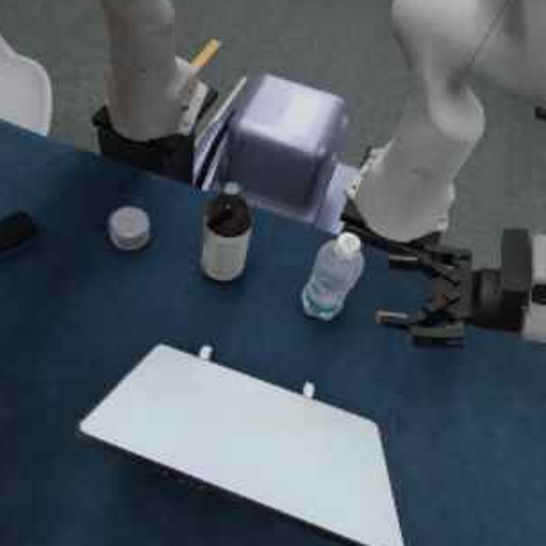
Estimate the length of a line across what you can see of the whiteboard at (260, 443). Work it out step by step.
Physical size ≈ 29.9 cm
Edge pixels: (114, 385), (395, 497)
Size in the image = √((395 - 114)² + (497 - 385)²) = 302 px
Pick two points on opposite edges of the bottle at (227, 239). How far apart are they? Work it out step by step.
Physical size ≈ 6.0 cm
Edge pixels: (203, 237), (247, 241)
Size in the image = √((247 - 203)² + (241 - 237)²) = 44 px
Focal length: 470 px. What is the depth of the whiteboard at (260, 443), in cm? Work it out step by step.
Depth = focal length · physical size / size in the image = 470 · 29.9 / 302 = 46.5 cm
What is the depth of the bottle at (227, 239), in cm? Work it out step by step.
Depth = focal length · physical size / size in the image = 470 · 6.0 / 44 = 64.1 cm
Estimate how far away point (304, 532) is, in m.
0.54
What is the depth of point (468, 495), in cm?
58.3
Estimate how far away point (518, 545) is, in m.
0.56
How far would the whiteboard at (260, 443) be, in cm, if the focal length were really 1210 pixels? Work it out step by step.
Depth = focal length · physical size / size in the image = 1210 · 29.9 / 302 = 119.8 cm
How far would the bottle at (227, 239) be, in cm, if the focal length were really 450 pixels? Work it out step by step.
Depth = focal length · physical size / size in the image = 450 · 6.0 / 44 = 61.4 cm
